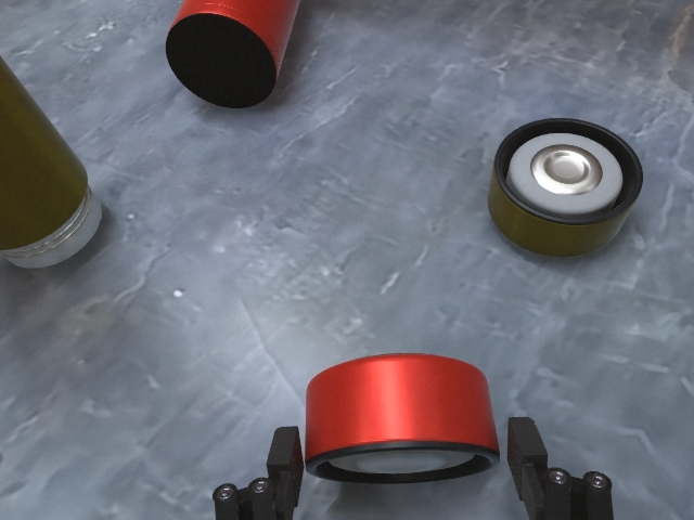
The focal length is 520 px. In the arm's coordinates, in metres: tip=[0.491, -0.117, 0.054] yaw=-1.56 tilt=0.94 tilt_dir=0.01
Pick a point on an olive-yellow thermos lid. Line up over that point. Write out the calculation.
Olive-yellow thermos lid: pixel (588, 169)
Spot straight below the gripper: (403, 463)
Gap right in the image ≈ 0.094 m
Gap up in the image ≈ 0.121 m
Image right, in the arm's axes = (cos(yaw), sin(yaw)) = (cos(-1.56), sin(-1.56)) = (0.011, -1.000)
Image up, in the arm's axes = (-sin(yaw), cos(yaw)) = (1.000, 0.011)
Move = gap right × image right + gap up × image up = 0.094 × (0.011, -1.000) + 0.121 × (1.000, 0.011) = (0.122, -0.093) m
Target = tip + move = (0.491, -0.117) + (0.122, -0.093) = (0.613, -0.210) m
Length of the move = √(0.122² + (-0.093)²) = 0.153 m
Lined up before the move (within 0.02 m)? 0.153 ≥ 0.02, so no
